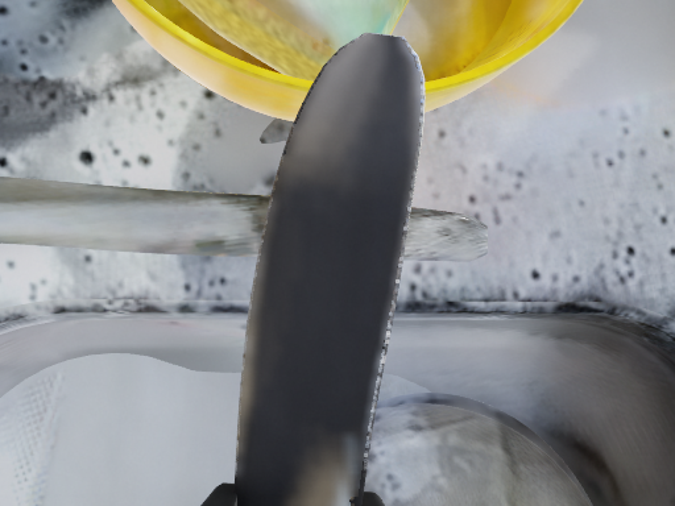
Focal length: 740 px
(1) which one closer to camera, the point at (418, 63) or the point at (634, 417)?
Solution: point at (418, 63)
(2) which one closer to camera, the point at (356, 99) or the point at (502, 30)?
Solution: point at (356, 99)
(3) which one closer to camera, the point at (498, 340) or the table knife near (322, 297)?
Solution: table knife near (322, 297)
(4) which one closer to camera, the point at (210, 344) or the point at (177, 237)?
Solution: point at (177, 237)
